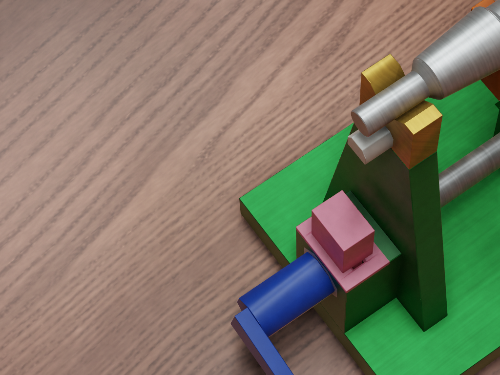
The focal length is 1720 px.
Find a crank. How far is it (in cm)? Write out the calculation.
Location: (289, 298)
Endpoints: (248, 349), (334, 288)
Span in the image = √((334 - 248)² + (349 - 288)²) = 105 px
Physical span ≈ 3.9 cm
Depth = focal length × physical span / span in the image = 1720 × 3.9 / 105 = 63.9 cm
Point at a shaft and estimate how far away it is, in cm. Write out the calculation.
Location: (458, 70)
Endpoints: (419, 53), (453, 93)
Span in the image = √((453 - 419)² + (93 - 53)²) = 52 px
Physical span ≈ 1.7 cm
Depth = focal length × physical span / span in the image = 1720 × 1.7 / 52 = 56.2 cm
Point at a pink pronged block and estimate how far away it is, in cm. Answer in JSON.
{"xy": [341, 218], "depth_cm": 61.9}
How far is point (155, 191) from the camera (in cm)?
72.4
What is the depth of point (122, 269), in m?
0.710
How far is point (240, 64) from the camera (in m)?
0.747
